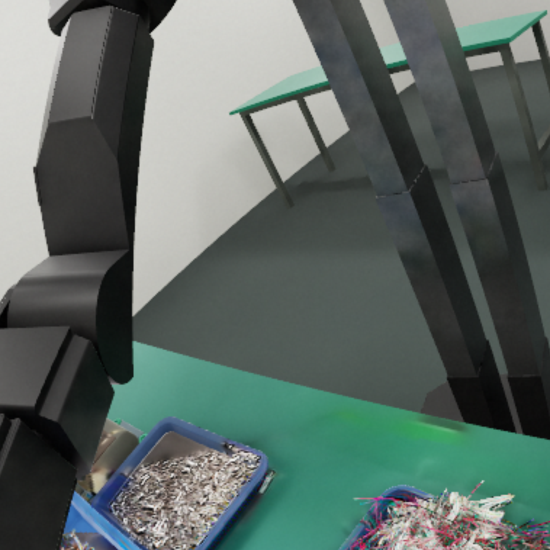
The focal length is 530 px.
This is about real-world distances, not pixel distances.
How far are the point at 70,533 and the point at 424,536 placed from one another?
45.3 cm

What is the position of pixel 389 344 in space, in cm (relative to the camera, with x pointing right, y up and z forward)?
(40.5, -24.7, 182.9)

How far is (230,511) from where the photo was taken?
478 millimetres

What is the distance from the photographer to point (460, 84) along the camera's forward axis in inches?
19.61

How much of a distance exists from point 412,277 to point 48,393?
1.556 ft

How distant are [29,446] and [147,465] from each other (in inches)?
13.33

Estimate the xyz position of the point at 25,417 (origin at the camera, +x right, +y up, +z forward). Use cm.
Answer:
(-16.8, -8.8, 31.5)

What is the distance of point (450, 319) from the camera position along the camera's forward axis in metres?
0.672

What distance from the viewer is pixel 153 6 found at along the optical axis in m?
0.490

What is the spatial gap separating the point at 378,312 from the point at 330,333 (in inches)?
8.11

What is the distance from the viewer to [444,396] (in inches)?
46.20

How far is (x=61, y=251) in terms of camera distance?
0.466 meters

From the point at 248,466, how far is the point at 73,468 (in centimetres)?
23.7

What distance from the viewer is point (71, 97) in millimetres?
428

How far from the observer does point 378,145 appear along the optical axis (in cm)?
57.3

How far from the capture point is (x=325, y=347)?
2003 mm

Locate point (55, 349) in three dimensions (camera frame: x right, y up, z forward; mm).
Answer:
(-156, -48, 351)
